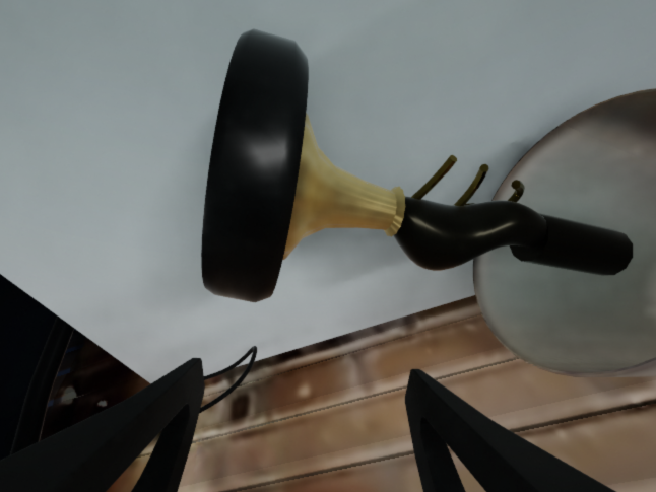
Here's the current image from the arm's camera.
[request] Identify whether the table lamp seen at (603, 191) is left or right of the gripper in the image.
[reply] Right!
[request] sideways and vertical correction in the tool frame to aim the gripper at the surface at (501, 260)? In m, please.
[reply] Shift 0.167 metres right and 0.031 metres down.
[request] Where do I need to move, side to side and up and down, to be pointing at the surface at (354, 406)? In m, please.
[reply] Adjust 0.053 metres right and 0.193 metres down.
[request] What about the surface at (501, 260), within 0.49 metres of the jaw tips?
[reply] yes
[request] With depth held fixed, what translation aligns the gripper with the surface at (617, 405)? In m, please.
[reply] You'd go 0.247 metres right and 0.125 metres down.
